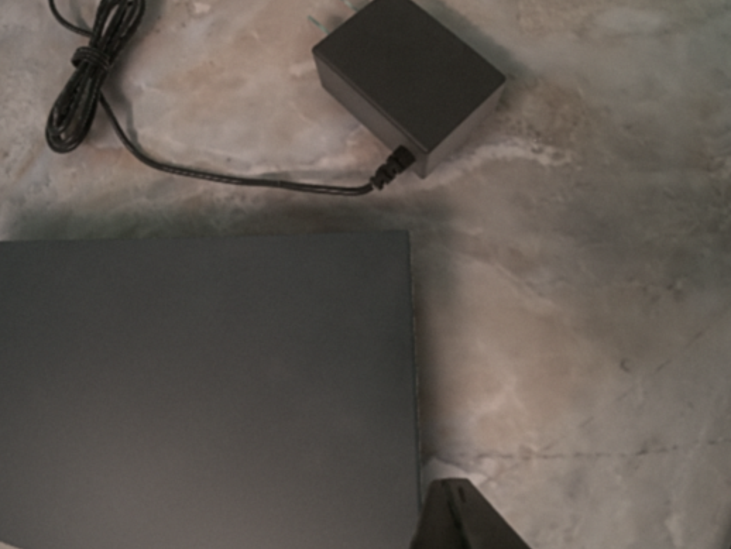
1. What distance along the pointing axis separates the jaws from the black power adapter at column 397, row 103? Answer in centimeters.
8.1 centimeters more.
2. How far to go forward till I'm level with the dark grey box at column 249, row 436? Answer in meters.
Approximately 0.041 meters.
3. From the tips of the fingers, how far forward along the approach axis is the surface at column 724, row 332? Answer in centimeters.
Estimated 7.6 centimeters.
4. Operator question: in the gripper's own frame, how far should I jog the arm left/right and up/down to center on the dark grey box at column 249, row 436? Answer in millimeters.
You'd move 46 millimeters to the left and 15 millimeters down.
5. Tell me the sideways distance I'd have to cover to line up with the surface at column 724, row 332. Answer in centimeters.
It's 10.5 centimeters to the right.
